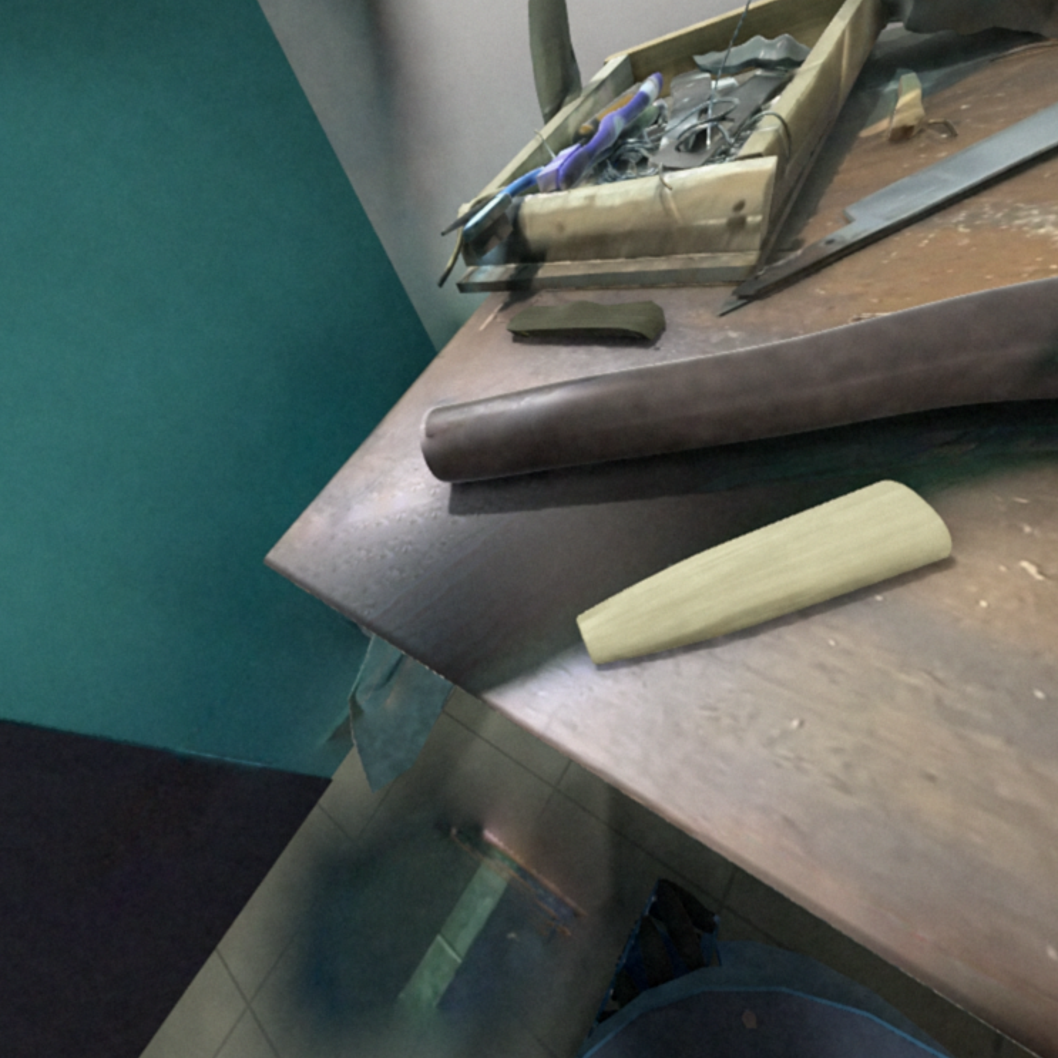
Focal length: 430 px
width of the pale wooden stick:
2.4 cm
